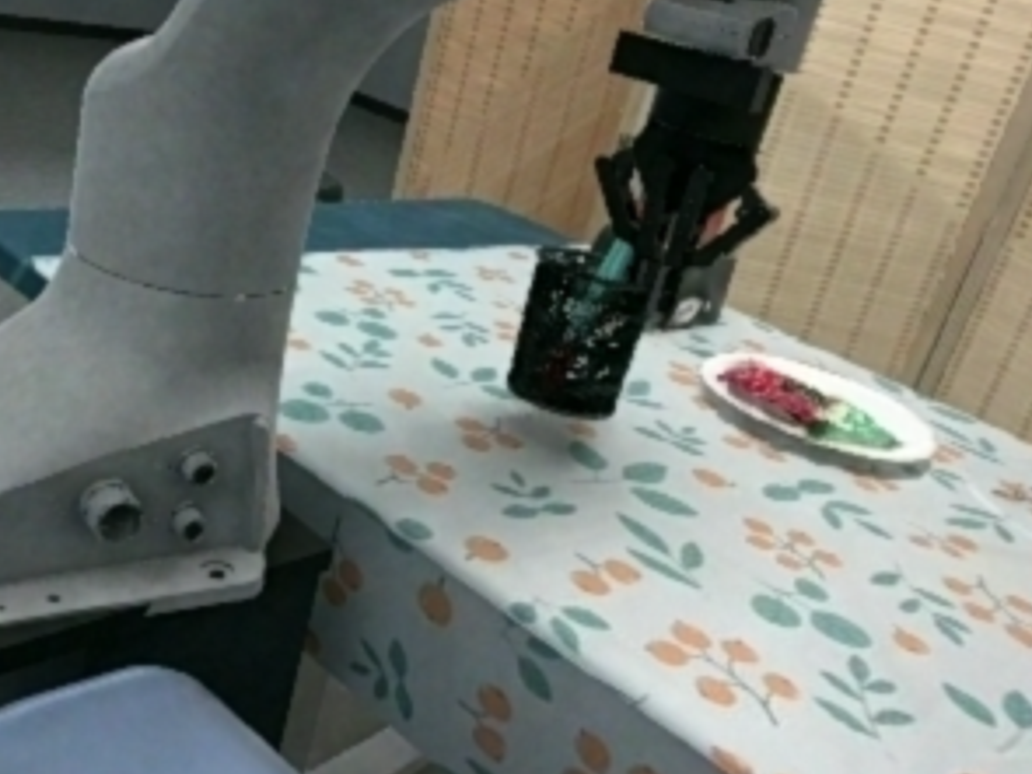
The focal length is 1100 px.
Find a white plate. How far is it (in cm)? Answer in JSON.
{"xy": [893, 411], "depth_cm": 102.0}
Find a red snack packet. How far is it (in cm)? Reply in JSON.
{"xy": [813, 404], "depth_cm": 95.7}
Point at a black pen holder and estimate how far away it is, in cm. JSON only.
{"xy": [599, 404], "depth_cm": 77.2}
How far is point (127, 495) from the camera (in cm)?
48.0
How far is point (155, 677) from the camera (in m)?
0.43
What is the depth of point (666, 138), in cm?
72.2
